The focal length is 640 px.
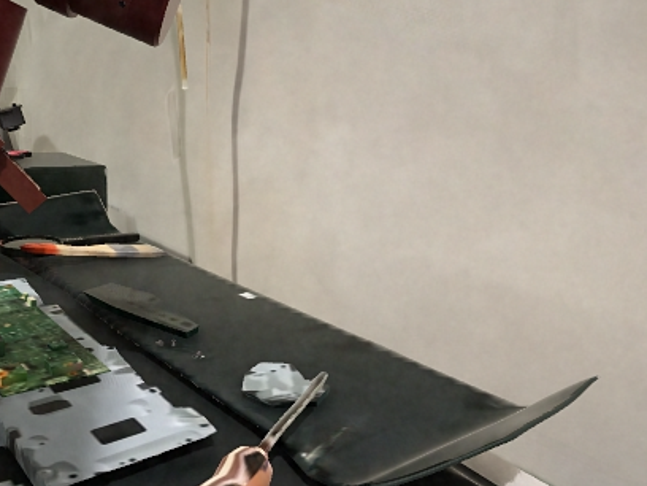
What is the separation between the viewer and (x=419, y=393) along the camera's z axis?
48.5 cm

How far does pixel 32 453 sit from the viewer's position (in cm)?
35.4

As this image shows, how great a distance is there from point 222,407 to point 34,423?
0.128m

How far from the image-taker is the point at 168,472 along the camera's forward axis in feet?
1.216

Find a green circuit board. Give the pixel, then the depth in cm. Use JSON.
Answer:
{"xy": [13, 321], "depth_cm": 53.5}

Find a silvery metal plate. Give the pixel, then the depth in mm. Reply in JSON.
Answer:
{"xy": [67, 445], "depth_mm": 366}

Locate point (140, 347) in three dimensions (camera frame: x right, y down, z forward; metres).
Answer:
(-0.158, 0.090, 0.541)

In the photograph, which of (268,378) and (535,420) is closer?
(535,420)

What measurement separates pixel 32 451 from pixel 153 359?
0.167 metres

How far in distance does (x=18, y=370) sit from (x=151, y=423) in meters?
0.113

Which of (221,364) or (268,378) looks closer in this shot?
(268,378)

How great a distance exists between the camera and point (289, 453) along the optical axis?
0.388 meters

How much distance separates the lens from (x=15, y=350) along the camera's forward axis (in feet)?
1.575

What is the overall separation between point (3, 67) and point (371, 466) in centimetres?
30.0

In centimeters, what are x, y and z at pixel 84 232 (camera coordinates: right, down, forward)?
(-33.5, -1.4, 87.6)

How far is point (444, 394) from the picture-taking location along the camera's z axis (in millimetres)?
486

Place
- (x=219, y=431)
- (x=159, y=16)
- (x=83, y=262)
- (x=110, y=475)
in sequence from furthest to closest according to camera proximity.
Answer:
(x=83, y=262) → (x=219, y=431) → (x=110, y=475) → (x=159, y=16)

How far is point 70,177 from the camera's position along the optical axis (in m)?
0.945

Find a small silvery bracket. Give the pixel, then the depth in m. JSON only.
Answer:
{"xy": [270, 383], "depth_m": 0.464}

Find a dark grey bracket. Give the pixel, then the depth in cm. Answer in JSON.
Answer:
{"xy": [164, 320], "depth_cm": 56.4}

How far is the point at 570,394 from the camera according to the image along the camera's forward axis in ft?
1.348
